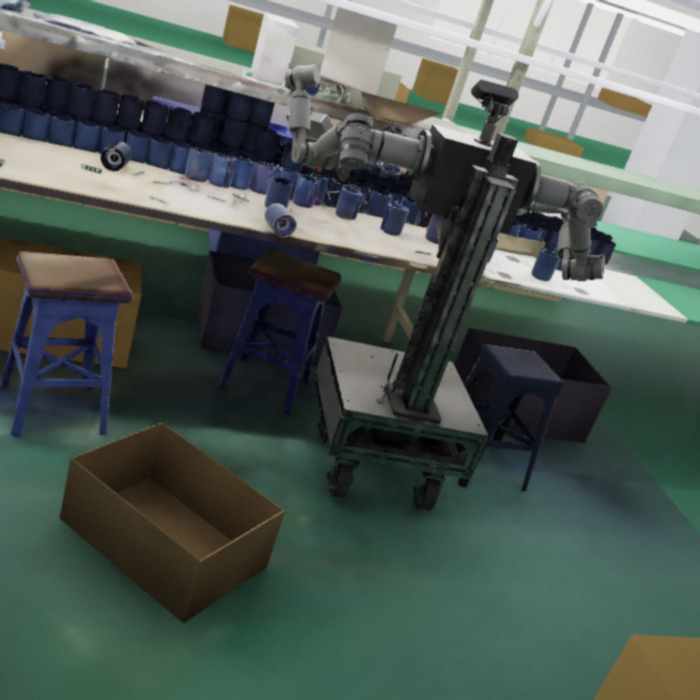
For this image, determine the depth of the blue stool at pixel (x=312, y=279). [cm] Answer: roughly 325 centimetres
What's the additional depth of point (x=391, y=175) compared with the white box at pixel (x=270, y=61) in cm? Answer: roughly 65 centimetres
Distance of the white box at pixel (x=270, y=61) relative to the blue stool at pixel (x=312, y=279) in cm? Answer: roughly 85 centimetres
